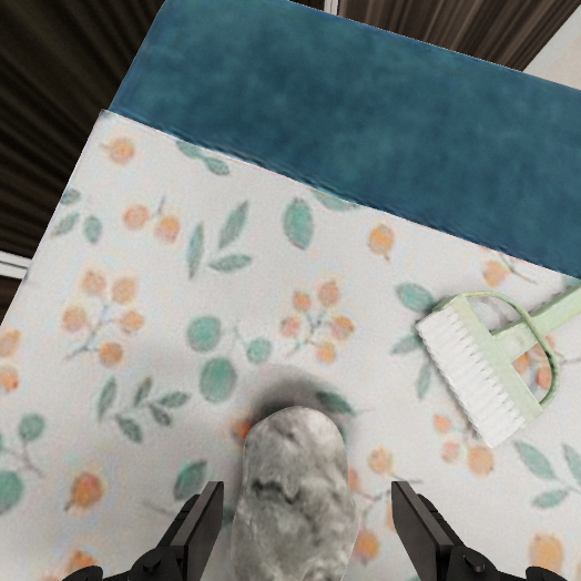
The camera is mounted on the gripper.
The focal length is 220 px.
Question: How far is the point at 167,271 away from the green brush seen at 479,385 (centimetres)? Just the number.
Answer: 25.8

Question: How far is the point at 22,513 away from the point at 557,383 (centimetres)? Just the number.
Answer: 40.9

Question: How far is the point at 282,429 away from the point at 202,207 (centimetres)? Just the number.
Answer: 18.7

